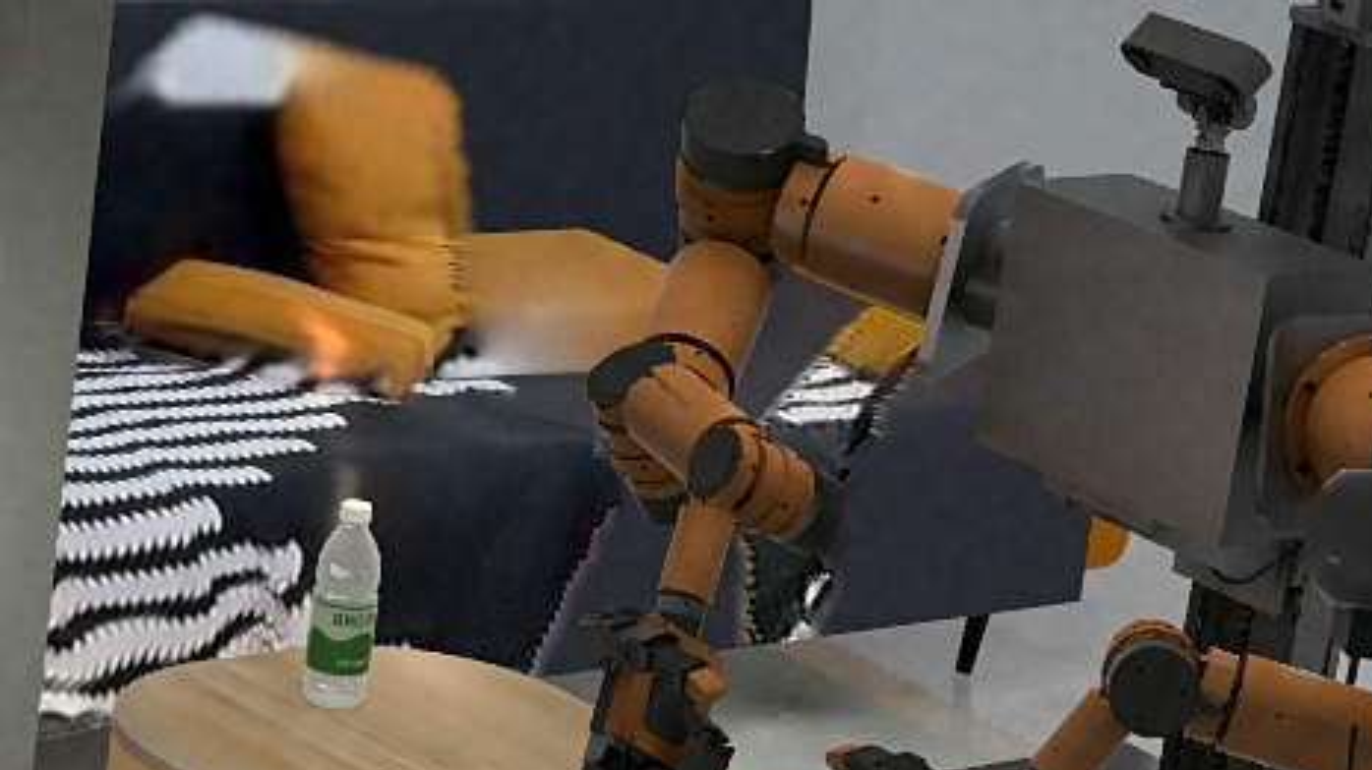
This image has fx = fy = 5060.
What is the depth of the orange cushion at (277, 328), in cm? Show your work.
Real size ≈ 37.3 cm
Endpoints: (135, 291), (430, 369)
Size in pixels = √((430 - 135)² + (369 - 291)²) = 305 px
Depth = focal length × real size / size in pixels = 5060 × 37.3 / 305 = 618.8 cm
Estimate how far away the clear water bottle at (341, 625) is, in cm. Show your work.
Real size ≈ 18.5 cm
Endpoints: (331, 707), (354, 522)
Size in pixels = √((354 - 331)² + (707 - 522)²) = 186 px
Depth = focal length × real size / size in pixels = 5060 × 18.5 / 186 = 503.3 cm
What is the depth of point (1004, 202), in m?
4.98
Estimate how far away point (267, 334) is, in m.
6.19
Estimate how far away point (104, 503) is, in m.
5.72
